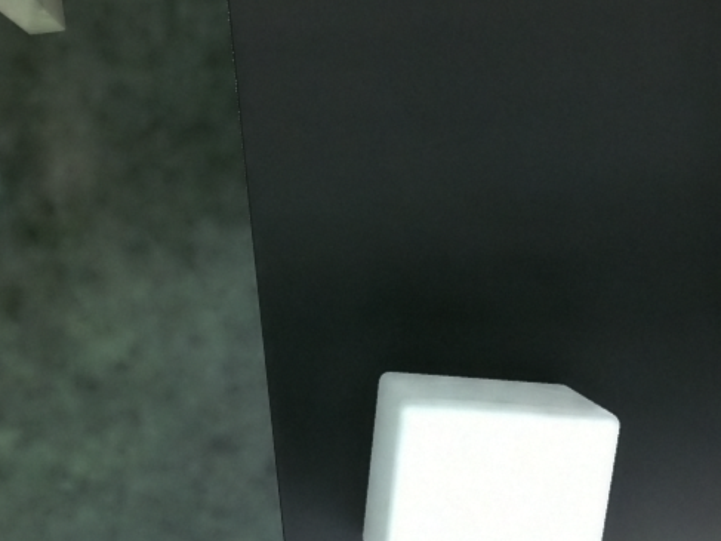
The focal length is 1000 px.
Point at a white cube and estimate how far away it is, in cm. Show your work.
Location: (489, 500)
Endpoints: (369, 482), (606, 500)
Span in the image = sqrt((606 - 369)^2 + (500 - 482)^2) = 238 px
Real span: about 3.8 cm
Depth = focal length * real span / span in the image = 1000 * 3.8 / 238 = 16.0 cm
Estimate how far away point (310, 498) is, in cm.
18.3
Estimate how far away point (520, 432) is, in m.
0.15
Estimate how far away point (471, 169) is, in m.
0.17
